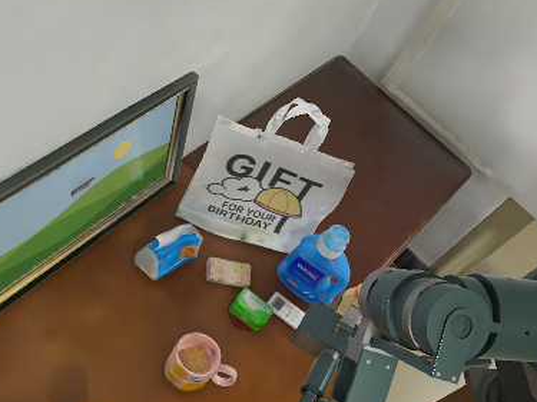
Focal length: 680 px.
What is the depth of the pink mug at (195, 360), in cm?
142.0
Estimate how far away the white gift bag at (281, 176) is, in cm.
156.3
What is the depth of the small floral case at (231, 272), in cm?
164.7
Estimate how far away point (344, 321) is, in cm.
124.4
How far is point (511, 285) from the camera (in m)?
0.743
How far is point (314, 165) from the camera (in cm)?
146.1
